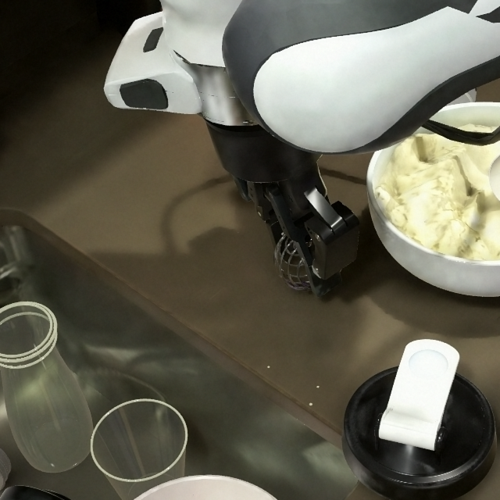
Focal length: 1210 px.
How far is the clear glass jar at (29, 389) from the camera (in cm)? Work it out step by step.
Physical size ≈ 5.6 cm
Edges: (4, 399), (72, 374)
Apparent size = √((72 - 4)² + (399 - 374)²) = 72 px
Depth = focal length · physical size / apparent size = 1210 · 5.6 / 72 = 94.1 cm
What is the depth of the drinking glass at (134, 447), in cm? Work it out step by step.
Physical size ≈ 7.5 cm
Edges: (96, 465), (185, 425)
Apparent size = √((185 - 96)² + (465 - 425)²) = 98 px
Depth = focal length · physical size / apparent size = 1210 · 7.5 / 98 = 92.6 cm
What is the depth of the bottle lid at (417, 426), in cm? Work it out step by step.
Physical size ≈ 9.7 cm
Edges: (373, 375), (471, 489)
Apparent size = √((471 - 373)² + (489 - 375)²) = 150 px
Depth = focal length · physical size / apparent size = 1210 · 9.7 / 150 = 78.2 cm
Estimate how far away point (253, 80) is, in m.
0.557
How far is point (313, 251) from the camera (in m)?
0.806
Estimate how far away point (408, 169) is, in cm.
88.2
